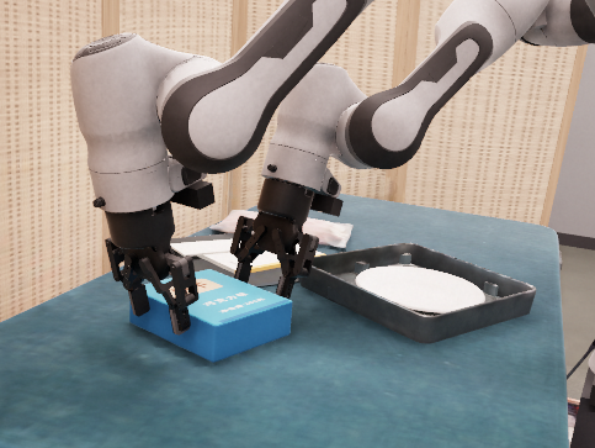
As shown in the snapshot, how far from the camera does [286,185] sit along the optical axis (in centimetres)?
96.9

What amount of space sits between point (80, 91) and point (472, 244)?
1.020m

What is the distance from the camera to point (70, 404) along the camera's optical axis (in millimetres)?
721

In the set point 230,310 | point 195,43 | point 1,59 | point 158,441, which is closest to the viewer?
point 158,441

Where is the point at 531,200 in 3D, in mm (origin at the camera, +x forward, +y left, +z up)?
(2104, -706, 70)

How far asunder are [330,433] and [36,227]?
97.9 centimetres

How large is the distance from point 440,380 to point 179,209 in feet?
4.028

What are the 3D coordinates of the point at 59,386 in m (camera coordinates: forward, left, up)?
(0.754, 0.259, -0.177)

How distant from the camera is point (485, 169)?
2.033 metres

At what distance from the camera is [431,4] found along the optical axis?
1880 millimetres

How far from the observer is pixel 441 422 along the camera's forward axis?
2.465 feet

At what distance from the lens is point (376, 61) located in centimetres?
192.5

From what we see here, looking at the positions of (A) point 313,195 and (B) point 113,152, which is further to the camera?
(A) point 313,195

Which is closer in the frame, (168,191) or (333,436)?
(333,436)

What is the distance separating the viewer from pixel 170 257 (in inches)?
31.27

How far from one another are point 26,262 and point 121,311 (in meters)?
0.576

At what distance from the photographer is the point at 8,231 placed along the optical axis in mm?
1388

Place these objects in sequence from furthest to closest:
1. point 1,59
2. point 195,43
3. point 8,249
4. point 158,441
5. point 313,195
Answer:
point 195,43, point 8,249, point 1,59, point 313,195, point 158,441

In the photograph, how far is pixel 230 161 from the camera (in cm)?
68.6

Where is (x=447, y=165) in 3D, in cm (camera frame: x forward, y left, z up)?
(200.6, -43.2, 16.6)

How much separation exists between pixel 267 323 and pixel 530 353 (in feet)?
1.209

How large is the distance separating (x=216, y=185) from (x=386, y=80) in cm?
57.7

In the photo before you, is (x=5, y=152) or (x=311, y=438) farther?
(x=5, y=152)
